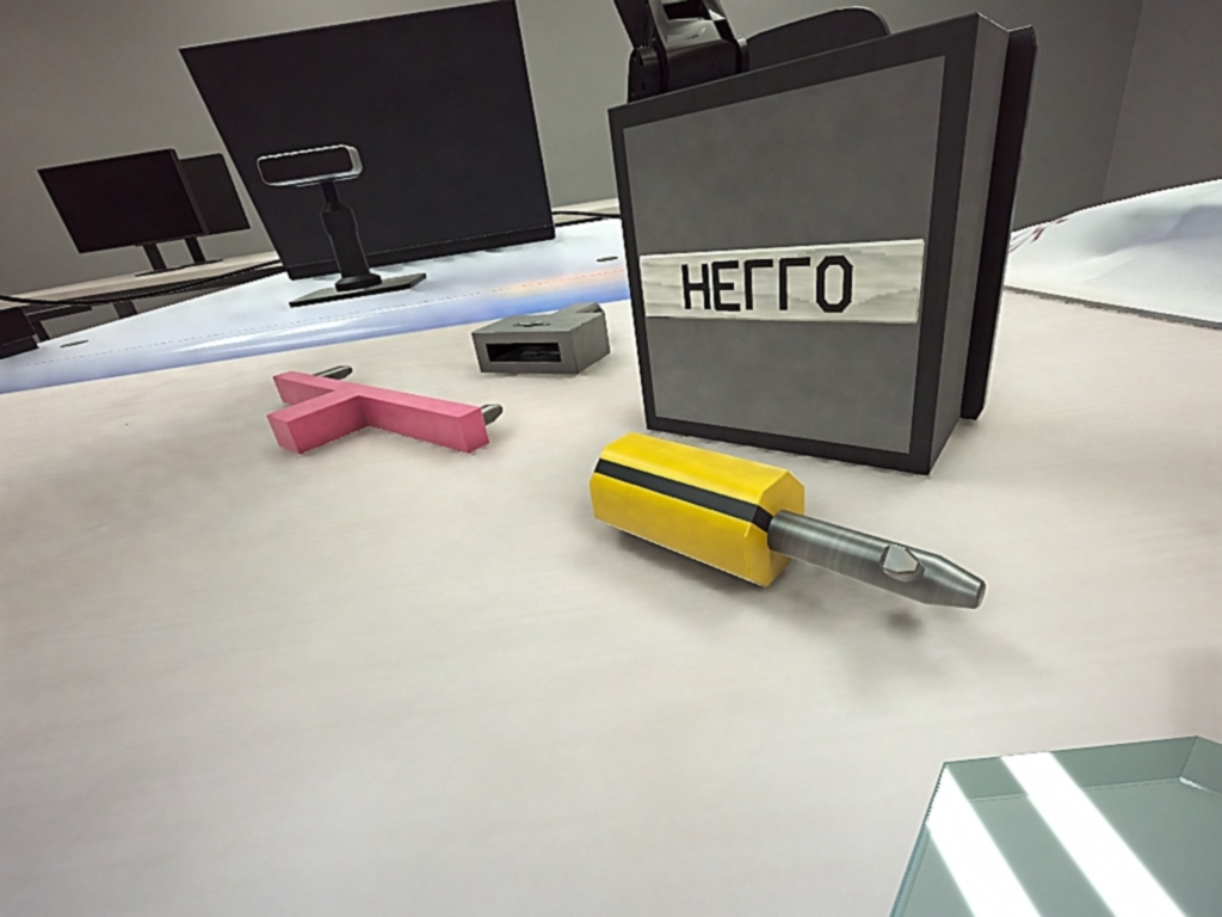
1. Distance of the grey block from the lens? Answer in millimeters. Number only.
185
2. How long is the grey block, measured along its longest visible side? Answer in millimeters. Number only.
47
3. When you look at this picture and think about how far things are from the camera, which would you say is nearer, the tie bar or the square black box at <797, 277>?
square black box
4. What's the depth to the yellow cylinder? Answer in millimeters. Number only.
81
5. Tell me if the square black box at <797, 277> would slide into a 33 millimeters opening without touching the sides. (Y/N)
N.
